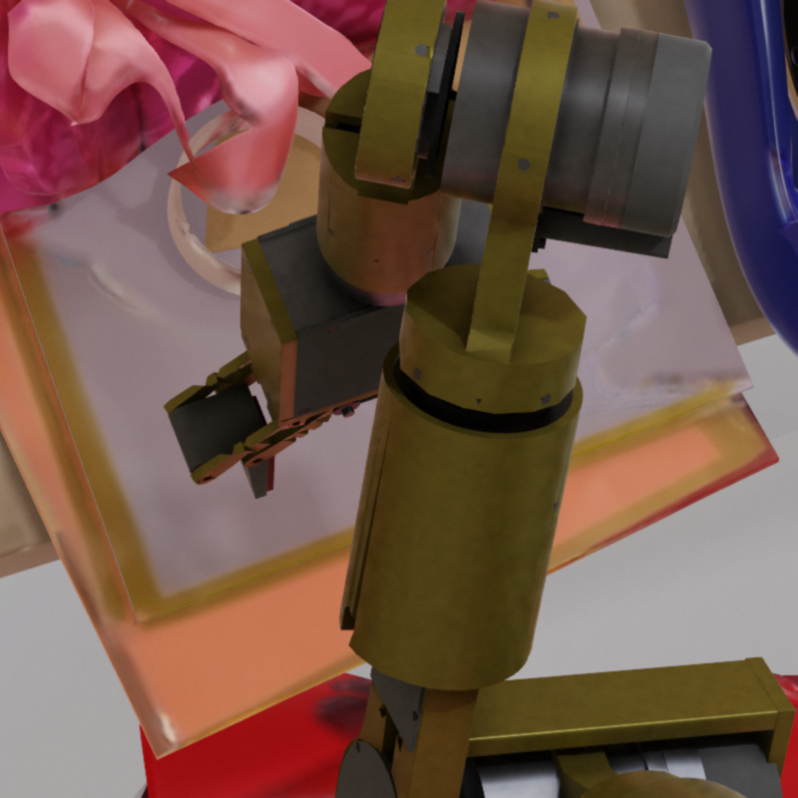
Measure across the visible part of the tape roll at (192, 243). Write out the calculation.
Physical size ≈ 4.9 cm
Opposite edges: (167, 200), (233, 293)
Size in the image = sqrt((233 - 167)^2 + (293 - 200)^2) = 114 px
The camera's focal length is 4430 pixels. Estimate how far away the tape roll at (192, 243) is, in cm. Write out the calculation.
Distance = focal length * physical size / size in the image = 4430 * 4.9 / 114 = 190.4 cm
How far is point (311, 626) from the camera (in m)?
1.846
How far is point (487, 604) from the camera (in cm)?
146.1
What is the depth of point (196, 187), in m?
1.849
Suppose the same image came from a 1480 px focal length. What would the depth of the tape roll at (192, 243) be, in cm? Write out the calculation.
Distance = focal length * physical size / size in the image = 1480 * 4.9 / 114 = 63.6 cm
